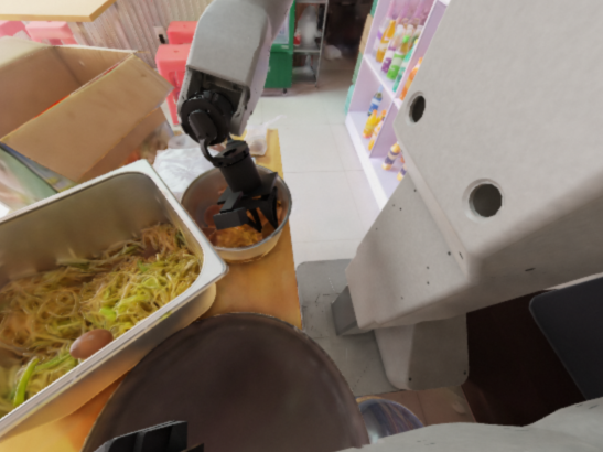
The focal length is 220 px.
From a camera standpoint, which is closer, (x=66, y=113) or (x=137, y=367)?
(x=137, y=367)

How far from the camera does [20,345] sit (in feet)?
0.99

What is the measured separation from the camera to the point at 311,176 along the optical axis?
5.365 feet

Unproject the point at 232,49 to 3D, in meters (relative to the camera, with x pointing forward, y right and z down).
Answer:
(0.290, -0.094, -0.237)

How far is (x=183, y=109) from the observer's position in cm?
28.4

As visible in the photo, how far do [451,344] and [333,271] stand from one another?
0.46 meters

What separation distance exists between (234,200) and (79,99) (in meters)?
0.33

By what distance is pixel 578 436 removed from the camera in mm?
164

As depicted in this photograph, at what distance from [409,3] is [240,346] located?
1979 millimetres

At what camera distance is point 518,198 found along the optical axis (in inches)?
5.73

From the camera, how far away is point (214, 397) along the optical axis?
315 mm

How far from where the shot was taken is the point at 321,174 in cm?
165.6

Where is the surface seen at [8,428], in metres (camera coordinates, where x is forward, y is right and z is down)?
(0.176, -0.252, 0.173)

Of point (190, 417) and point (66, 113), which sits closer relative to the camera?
point (190, 417)

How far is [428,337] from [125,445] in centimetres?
77.6

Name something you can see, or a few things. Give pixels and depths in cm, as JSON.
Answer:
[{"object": "white plastic bag", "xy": [171, 152], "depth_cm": 52.4}]

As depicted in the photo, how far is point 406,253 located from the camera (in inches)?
14.31

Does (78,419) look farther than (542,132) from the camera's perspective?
Yes
